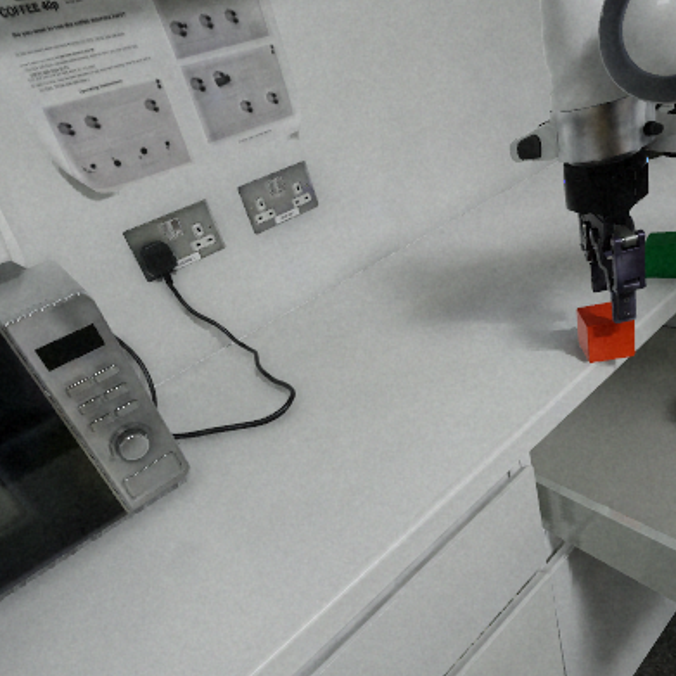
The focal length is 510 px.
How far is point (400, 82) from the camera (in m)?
1.019
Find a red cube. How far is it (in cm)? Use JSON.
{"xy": [593, 322], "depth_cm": 57.0}
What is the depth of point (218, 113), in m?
0.824
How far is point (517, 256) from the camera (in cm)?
91.2
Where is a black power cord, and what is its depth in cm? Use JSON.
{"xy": [151, 256], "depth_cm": 79.4}
